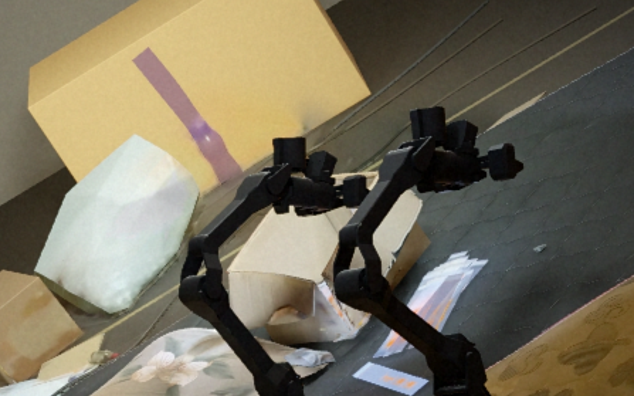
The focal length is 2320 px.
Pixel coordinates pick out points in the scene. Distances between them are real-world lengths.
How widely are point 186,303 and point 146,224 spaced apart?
5.082 ft

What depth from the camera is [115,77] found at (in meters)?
6.123

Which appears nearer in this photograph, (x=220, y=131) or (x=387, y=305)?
(x=387, y=305)

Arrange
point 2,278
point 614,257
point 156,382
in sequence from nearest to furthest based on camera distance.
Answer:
point 614,257, point 156,382, point 2,278

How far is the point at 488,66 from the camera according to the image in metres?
5.898

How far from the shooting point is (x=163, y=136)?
6.188 m

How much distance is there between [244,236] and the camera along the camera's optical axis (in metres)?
5.797

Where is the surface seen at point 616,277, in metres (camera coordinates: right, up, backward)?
(0.558, -0.148, -4.354)

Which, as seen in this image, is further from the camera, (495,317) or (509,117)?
(509,117)

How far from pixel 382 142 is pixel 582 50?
564 millimetres

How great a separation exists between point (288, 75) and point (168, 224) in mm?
581

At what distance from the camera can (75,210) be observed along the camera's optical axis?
5845 mm

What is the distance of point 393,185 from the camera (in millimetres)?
3986

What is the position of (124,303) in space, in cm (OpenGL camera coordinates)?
(-48.2, -26.3, -579.1)

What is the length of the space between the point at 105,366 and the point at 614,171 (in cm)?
135.8

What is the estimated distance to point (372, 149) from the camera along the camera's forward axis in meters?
5.833

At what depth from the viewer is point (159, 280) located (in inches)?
230.78
